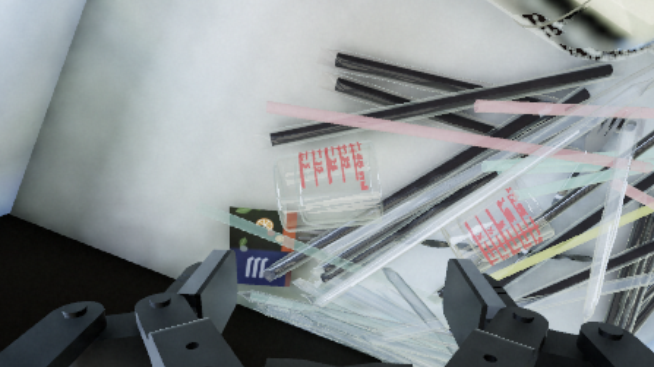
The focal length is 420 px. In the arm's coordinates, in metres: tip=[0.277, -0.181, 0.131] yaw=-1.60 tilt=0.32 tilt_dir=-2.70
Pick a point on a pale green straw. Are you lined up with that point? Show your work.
Pale green straw: at (312, 252)
Going straight down, the gripper lands at: (324, 192)
Error right in the image ≈ -0.005 m
Error up in the image ≈ -0.053 m
Image right, in the arm's axes = (cos(yaw), sin(yaw)) = (cos(-1.60), sin(-1.60)) = (-0.029, -1.000)
Image up, in the arm's axes = (-sin(yaw), cos(yaw)) = (1.000, -0.029)
Move = error right × image right + error up × image up = -0.005 × (-0.029, -1.000) + (-0.053) × (1.000, -0.029) = (-0.053, 0.007) m
Target = tip + move = (0.277, -0.181) + (-0.053, 0.007) = (0.224, -0.174) m
Length of the move = √((-0.053)² + 0.007²) = 0.053 m
Lined up (within 0.02 m)? 0.053 ≥ 0.02, so no
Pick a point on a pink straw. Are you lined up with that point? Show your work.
Pink straw: at (281, 111)
Going straight down, the gripper lands at: (324, 192)
Error right in the image ≈ -0.019 m
Error up in the image ≈ 0.031 m
Image right, in the arm's axes = (cos(yaw), sin(yaw)) = (cos(-1.60), sin(-1.60)) = (-0.029, -1.000)
Image up, in the arm's axes = (-sin(yaw), cos(yaw)) = (1.000, -0.029)
Move = error right × image right + error up × image up = -0.019 × (-0.029, -1.000) + 0.031 × (1.000, -0.029) = (0.032, 0.018) m
Target = tip + move = (0.277, -0.181) + (0.032, 0.018) = (0.309, -0.163) m
Length of the move = √(0.032² + 0.018²) = 0.037 m
Lined up (within 0.02 m)? 0.037 ≥ 0.02, so no
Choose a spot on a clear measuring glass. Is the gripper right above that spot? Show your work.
Clear measuring glass: at (338, 183)
Going straight down, the gripper lands at: (324, 192)
Error right in the image ≈ 0.007 m
Error up in the image ≈ 0.004 m
Image right, in the arm's axes = (cos(yaw), sin(yaw)) = (cos(-1.60), sin(-1.60)) = (-0.029, -1.000)
Image up, in the arm's axes = (-sin(yaw), cos(yaw)) = (1.000, -0.029)
Move = error right × image right + error up × image up = 0.007 × (-0.029, -1.000) + 0.004 × (1.000, -0.029) = (0.004, -0.007) m
Target = tip + move = (0.277, -0.181) + (0.004, -0.007) = (0.281, -0.188) m
Length of the move = √(0.004² + (-0.007)²) = 0.008 m
Lined up (within 0.02 m)? 0.008 < 0.02, so yes
